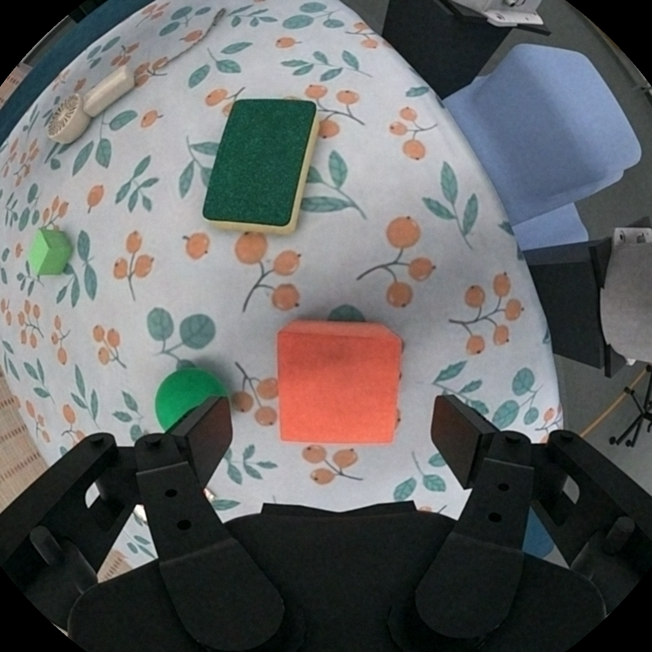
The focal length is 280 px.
Operator: Which is more close to camera, the spot at pixel (425, 75) or the small light green cube located at (48, 245)?
Robot: the small light green cube located at (48, 245)
Operator: Quick check: how far is the beige mini fan located at (125, 83) from the orange cube block located at (330, 401)?
Robot: 390 mm
Operator: How far from the spot at pixel (425, 75) is the small light green cube located at (48, 245)?
Robot: 585 mm
Operator: The spot at pixel (241, 80) is further than the spot at pixel (296, 369) by how much?
Robot: 33 mm
Operator: Does the camera see the orange cube block located at (330, 401) from a shorter distance than the spot at pixel (400, 185)?
Robot: yes
Operator: I want to know how far the spot at pixel (296, 369) is from the spot at pixel (191, 174).
Robot: 195 mm
